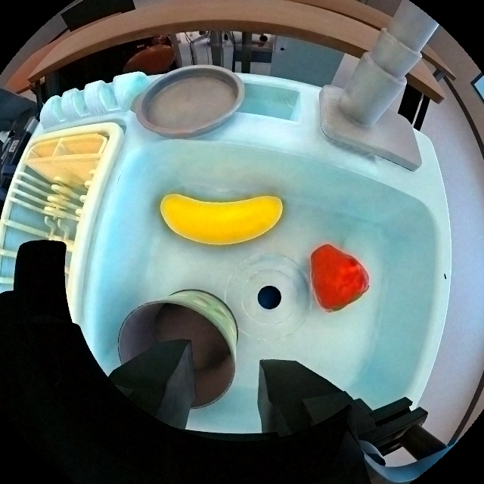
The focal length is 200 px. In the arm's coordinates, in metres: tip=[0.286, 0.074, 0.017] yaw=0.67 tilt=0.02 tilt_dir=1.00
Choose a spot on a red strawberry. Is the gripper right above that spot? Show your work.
Red strawberry: at (337, 278)
Where the gripper would land: (231, 328)
Error right in the image ≈ 0.063 m
Error up in the image ≈ 0.037 m
Image right, in the arm's axes = (cos(yaw), sin(yaw)) = (cos(0.67), sin(0.67)) = (0.784, 0.621)
Image up, in the arm's axes = (-sin(yaw), cos(yaw)) = (-0.621, 0.784)
Move = error right × image right + error up × image up = 0.063 × (0.784, 0.621) + 0.037 × (-0.621, 0.784) = (0.026, 0.068) m
Target = tip + move = (0.286, 0.074) + (0.026, 0.068) = (0.312, 0.142) m
Length of the move = √(0.026² + 0.068²) = 0.073 m
Lined up (within 0.02 m)? 0.073 ≥ 0.02, so no
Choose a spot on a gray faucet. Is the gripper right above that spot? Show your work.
Gray faucet: at (397, 144)
Where the gripper would land: (231, 328)
Error right in the image ≈ 0.109 m
Error up in the image ≈ 0.119 m
Image right, in the arm's axes = (cos(yaw), sin(yaw)) = (cos(0.67), sin(0.67)) = (0.784, 0.621)
Image up, in the arm's axes = (-sin(yaw), cos(yaw)) = (-0.621, 0.784)
Move = error right × image right + error up × image up = 0.109 × (0.784, 0.621) + 0.119 × (-0.621, 0.784) = (0.012, 0.161) m
Target = tip + move = (0.286, 0.074) + (0.012, 0.161) = (0.298, 0.235) m
Length of the move = √(0.012² + 0.161²) = 0.161 m
Lined up (within 0.02 m)? 0.161 ≥ 0.02, so no
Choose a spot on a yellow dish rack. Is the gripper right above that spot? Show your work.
Yellow dish rack: at (76, 150)
Where the gripper would land: (231, 328)
Error right in the image ≈ -0.119 m
Error up in the image ≈ 0.126 m
Image right, in the arm's axes = (cos(yaw), sin(yaw)) = (cos(0.67), sin(0.67)) = (0.784, 0.621)
Image up, in the arm's axes = (-sin(yaw), cos(yaw)) = (-0.621, 0.784)
Move = error right × image right + error up × image up = -0.119 × (0.784, 0.621) + 0.126 × (-0.621, 0.784) = (-0.172, 0.025) m
Target = tip + move = (0.286, 0.074) + (-0.172, 0.025) = (0.114, 0.099) m
Length of the move = √((-0.172)² + 0.025²) = 0.174 m
Lined up (within 0.02 m)? 0.174 ≥ 0.02, so no
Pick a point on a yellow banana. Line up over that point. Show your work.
Yellow banana: at (215, 221)
Where the gripper would land: (231, 328)
Error right in the image ≈ -0.009 m
Error up in the image ≈ 0.072 m
Image right, in the arm's axes = (cos(yaw), sin(yaw)) = (cos(0.67), sin(0.67)) = (0.784, 0.621)
Image up, in the arm's axes = (-sin(yaw), cos(yaw)) = (-0.621, 0.784)
Move = error right × image right + error up × image up = -0.009 × (0.784, 0.621) + 0.072 × (-0.621, 0.784) = (-0.052, 0.051) m
Target = tip + move = (0.286, 0.074) + (-0.052, 0.051) = (0.234, 0.125) m
Length of the move = √((-0.052)² + 0.051²) = 0.073 m
Lined up before moving (within 0.02 m)? 0.073 ≥ 0.02, so no
